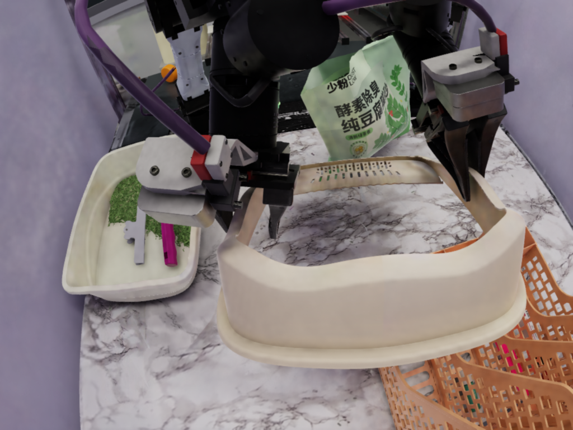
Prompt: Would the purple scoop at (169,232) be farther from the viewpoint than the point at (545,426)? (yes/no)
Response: yes

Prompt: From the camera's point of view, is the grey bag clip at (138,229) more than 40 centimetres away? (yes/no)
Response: yes

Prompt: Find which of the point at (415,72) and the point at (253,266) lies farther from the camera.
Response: the point at (415,72)

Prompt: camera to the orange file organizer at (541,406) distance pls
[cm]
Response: about 15.1 centimetres

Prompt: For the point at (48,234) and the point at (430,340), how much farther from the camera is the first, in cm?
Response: about 27.3 centimetres

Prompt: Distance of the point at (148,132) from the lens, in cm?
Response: about 76.8 centimetres

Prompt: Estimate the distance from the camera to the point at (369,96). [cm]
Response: about 43.8 centimetres

